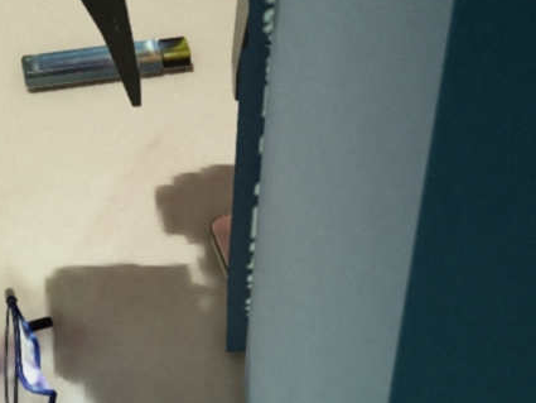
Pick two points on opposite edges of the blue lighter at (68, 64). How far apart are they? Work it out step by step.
True size ≈ 1.7 cm
Opposite edges: (67, 50), (71, 82)
Size in pixels = √((71 − 67)² + (82 − 50)²) = 32 px
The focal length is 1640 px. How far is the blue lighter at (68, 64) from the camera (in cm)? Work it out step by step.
Distance = focal length × true size / size in pixels = 1640 × 1.7 / 32 = 87.1 cm
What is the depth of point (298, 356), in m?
0.560
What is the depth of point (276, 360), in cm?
61.9
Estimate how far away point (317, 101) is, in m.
0.510
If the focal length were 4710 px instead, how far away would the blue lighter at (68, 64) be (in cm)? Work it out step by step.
Distance = focal length × true size / size in pixels = 4710 × 1.7 / 32 = 250.2 cm
